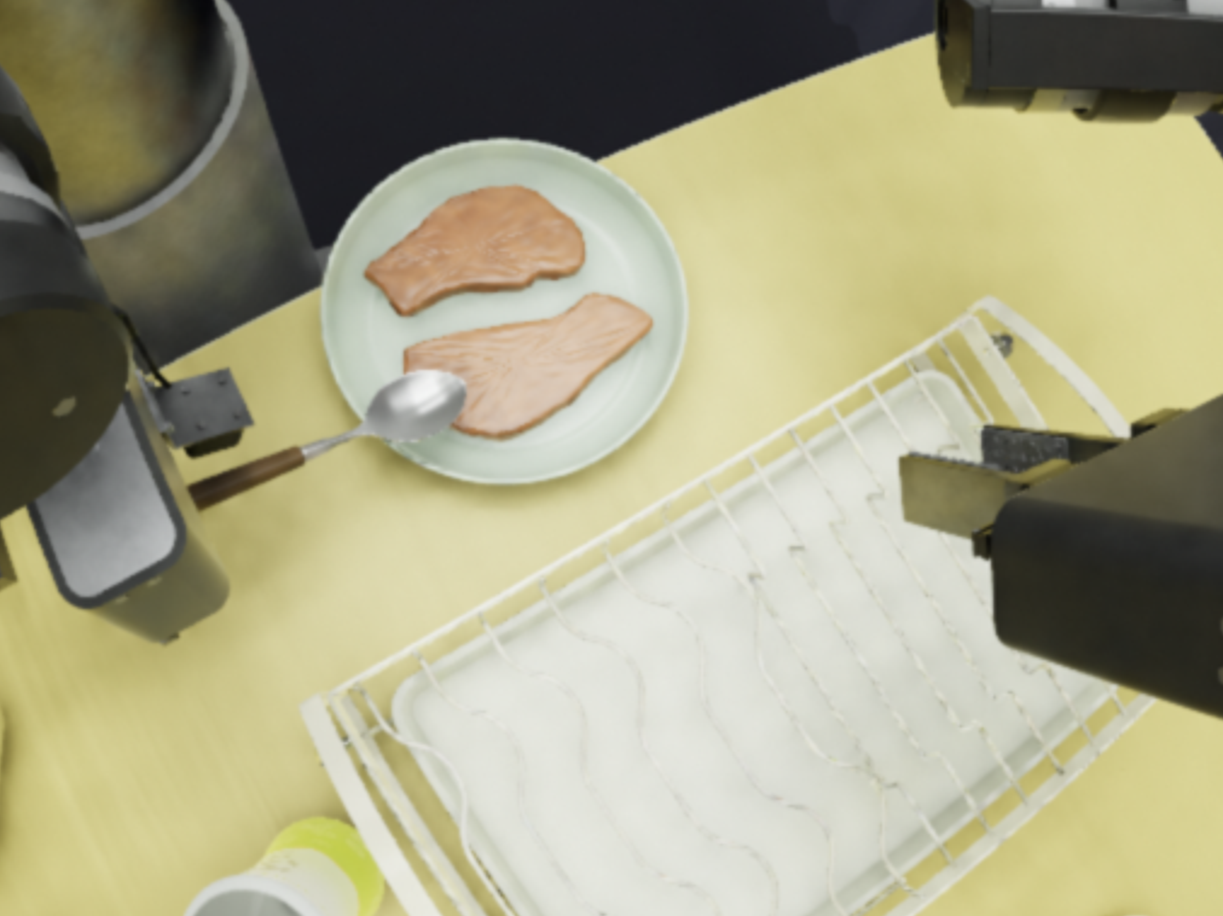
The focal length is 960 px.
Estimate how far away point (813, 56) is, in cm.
158.8
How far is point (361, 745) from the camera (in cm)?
38.0
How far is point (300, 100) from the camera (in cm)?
132.2
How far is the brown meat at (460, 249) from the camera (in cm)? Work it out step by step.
Real span ≈ 12.7 cm
Endpoints: (362, 274), (574, 221)
Apparent span = √((574 − 362)² + (274 − 221)²) = 219 px
Distance = focal length × real span ÷ apparent span = 960 × 12.7 ÷ 219 = 55.7 cm
